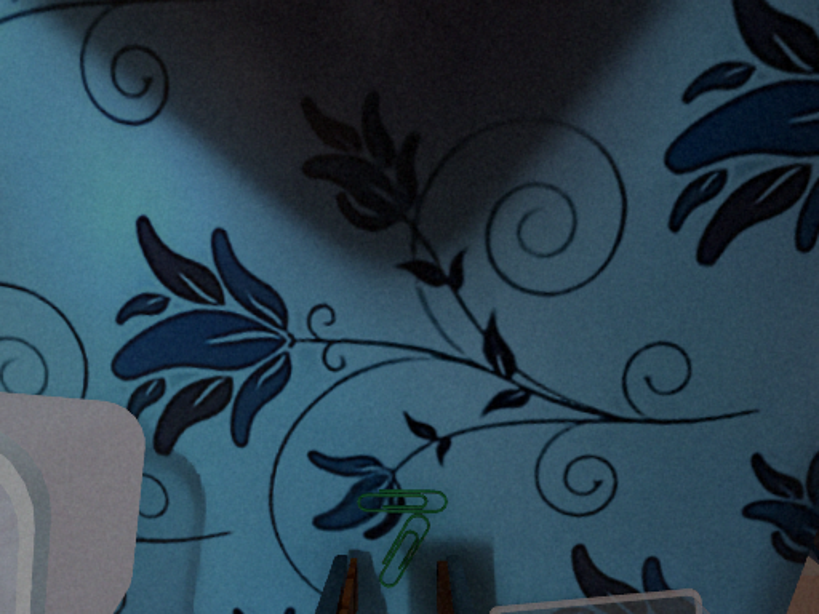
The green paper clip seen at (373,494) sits 13 cm from the camera.
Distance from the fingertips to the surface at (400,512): 2 cm.
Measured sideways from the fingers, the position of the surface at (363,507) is 1 cm left.
